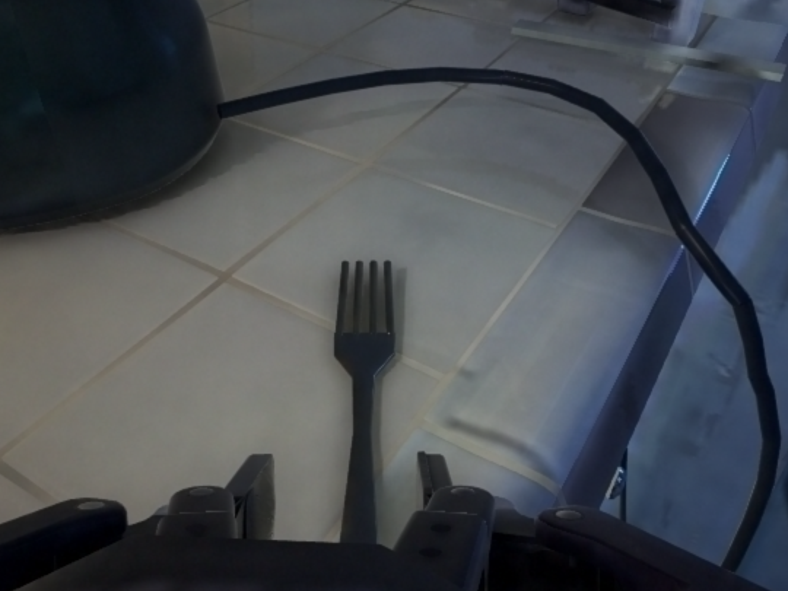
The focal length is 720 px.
**Question:** Fingertips to the fork, what's the distance in millimetres? Tell me briefly.
**Answer:** About 80 millimetres.

**Question:** Which is nearer the gripper: the spot at pixel x=690, y=92, or the spot at pixel x=445, y=238? Tell me briefly.
**Answer:** The spot at pixel x=445, y=238 is the closer one.

**Question:** The spot at pixel x=714, y=221 closer than 400 millimetres to the fingertips?
**Answer:** yep

